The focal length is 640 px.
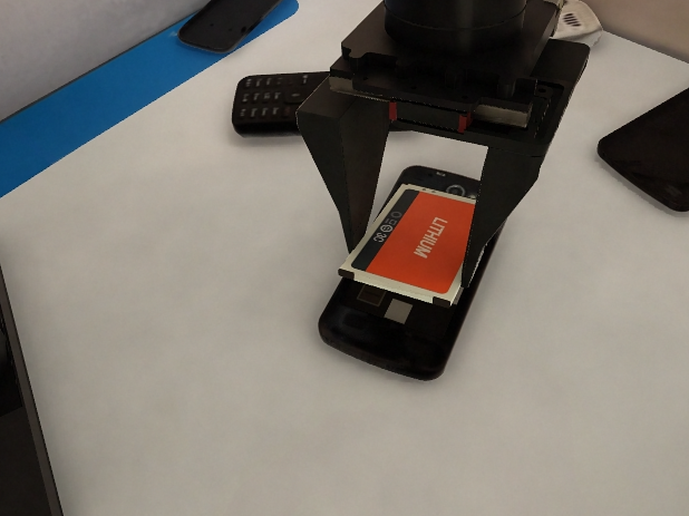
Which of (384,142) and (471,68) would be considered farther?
(384,142)

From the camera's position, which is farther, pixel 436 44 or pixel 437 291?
pixel 437 291

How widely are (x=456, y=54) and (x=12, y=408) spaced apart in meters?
0.249

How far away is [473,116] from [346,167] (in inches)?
2.45

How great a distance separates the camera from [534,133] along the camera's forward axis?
9.23 inches

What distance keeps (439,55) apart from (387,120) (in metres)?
0.068

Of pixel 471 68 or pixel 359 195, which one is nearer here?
pixel 471 68

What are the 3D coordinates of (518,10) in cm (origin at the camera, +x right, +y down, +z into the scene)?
(6.7, -9.5, 24.4)

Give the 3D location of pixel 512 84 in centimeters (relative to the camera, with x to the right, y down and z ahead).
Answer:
(6.0, -6.3, 22.8)

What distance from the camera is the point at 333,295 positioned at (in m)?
0.331

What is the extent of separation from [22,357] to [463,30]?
0.270m

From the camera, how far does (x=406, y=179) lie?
37.7 cm

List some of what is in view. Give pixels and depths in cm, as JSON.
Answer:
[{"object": "black back cover", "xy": [207, 32], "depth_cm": 50.2}, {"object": "orange phone battery", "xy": [424, 249], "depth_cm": 31.1}]

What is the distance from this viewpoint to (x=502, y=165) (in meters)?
0.241

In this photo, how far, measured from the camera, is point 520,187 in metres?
0.244

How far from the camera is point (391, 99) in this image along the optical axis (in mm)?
246

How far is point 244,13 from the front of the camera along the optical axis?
515 mm

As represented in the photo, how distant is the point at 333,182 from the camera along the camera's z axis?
28.4cm
